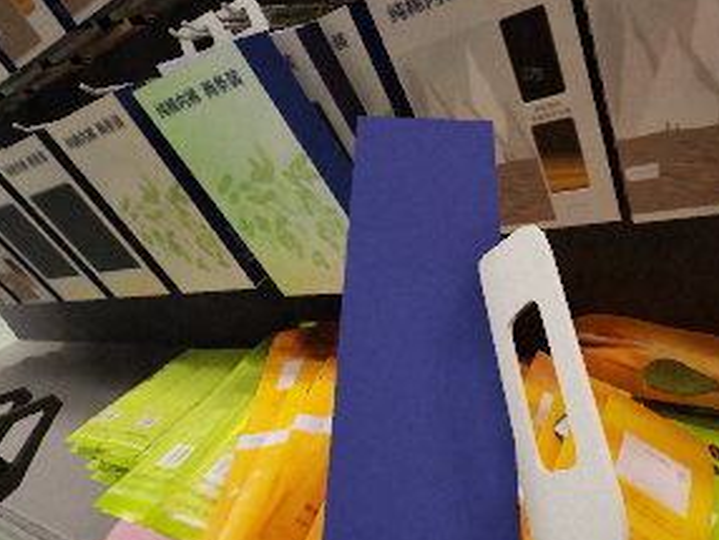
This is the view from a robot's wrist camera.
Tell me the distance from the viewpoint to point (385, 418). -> 3.3 inches.
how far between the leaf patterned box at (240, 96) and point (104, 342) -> Estimated: 55.9 inches.
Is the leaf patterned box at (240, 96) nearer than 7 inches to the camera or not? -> No
